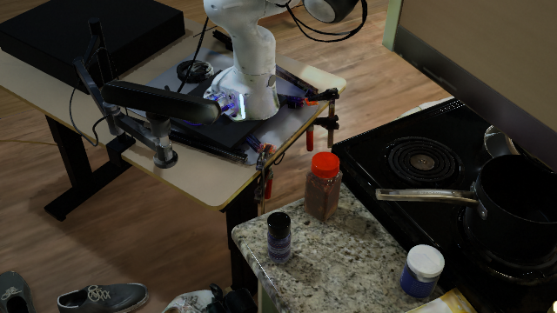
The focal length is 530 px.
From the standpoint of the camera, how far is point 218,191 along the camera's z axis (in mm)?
1316

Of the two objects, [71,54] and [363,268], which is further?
[71,54]

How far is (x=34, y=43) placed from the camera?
1.619 metres

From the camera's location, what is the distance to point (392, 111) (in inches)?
109.78

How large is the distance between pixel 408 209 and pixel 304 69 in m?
0.771

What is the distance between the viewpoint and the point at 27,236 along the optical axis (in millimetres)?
2132

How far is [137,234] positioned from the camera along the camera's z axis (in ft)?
7.068

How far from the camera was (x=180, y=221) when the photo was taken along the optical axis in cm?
221.0

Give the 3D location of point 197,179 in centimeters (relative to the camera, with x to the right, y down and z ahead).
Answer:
(-20.8, 5.9, 134.4)

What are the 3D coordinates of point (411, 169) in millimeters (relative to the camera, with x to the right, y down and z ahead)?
(289, 27, 1148)

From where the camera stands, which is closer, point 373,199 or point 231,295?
point 373,199

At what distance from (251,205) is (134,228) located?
820 millimetres

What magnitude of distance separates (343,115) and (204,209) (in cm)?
93.3

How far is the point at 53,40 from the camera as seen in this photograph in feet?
5.368

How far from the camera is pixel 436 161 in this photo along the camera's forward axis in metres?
1.166

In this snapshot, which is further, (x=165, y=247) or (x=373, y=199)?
(x=165, y=247)

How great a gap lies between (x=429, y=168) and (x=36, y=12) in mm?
1383
